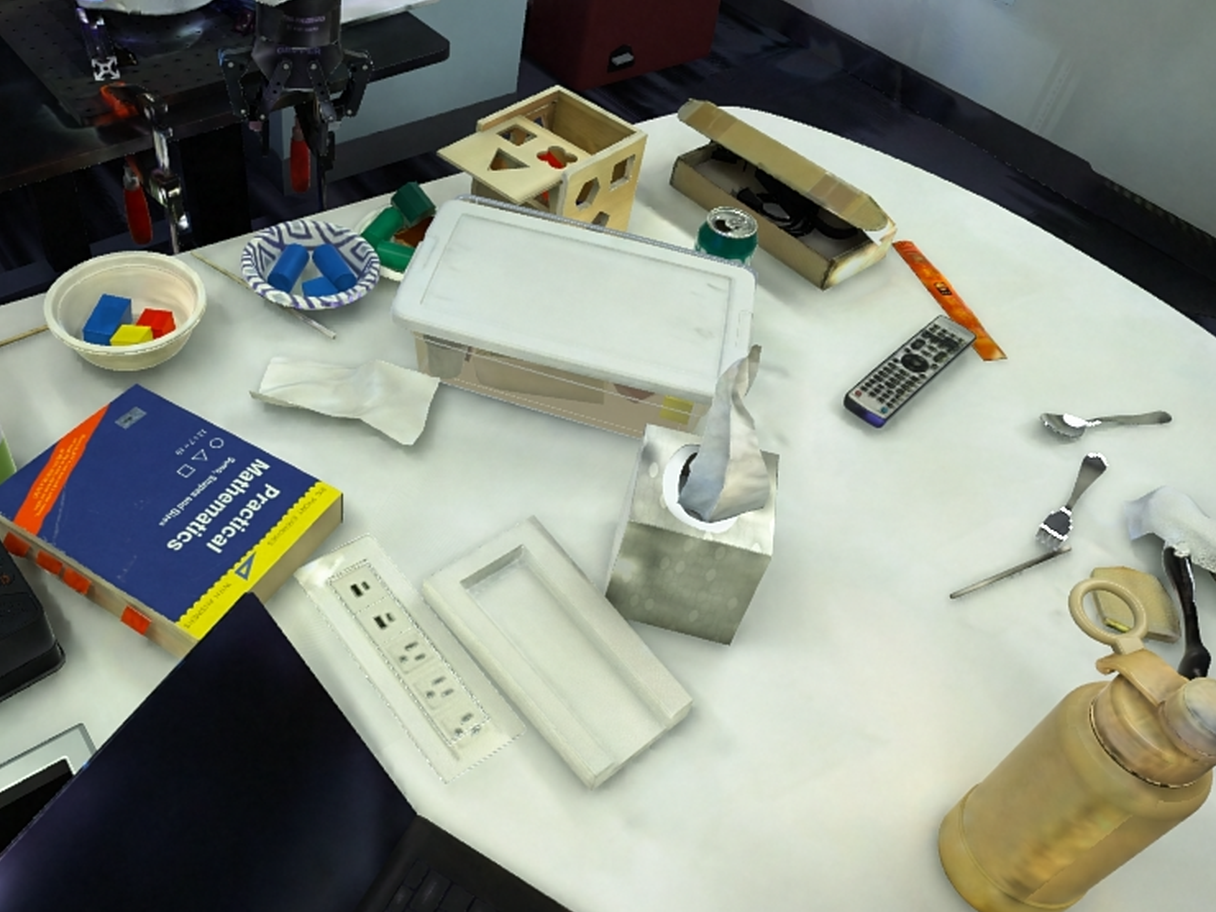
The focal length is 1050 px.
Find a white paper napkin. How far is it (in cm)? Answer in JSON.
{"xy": [401, 397], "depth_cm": 103.5}
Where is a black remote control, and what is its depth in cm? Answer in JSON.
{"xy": [926, 355], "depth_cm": 114.5}
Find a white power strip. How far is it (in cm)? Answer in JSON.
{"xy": [396, 620], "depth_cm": 87.8}
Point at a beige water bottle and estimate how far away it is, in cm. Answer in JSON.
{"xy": [1016, 861], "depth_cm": 69.8}
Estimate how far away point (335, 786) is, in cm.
70.2
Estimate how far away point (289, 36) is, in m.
0.917
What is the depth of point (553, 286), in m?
1.018
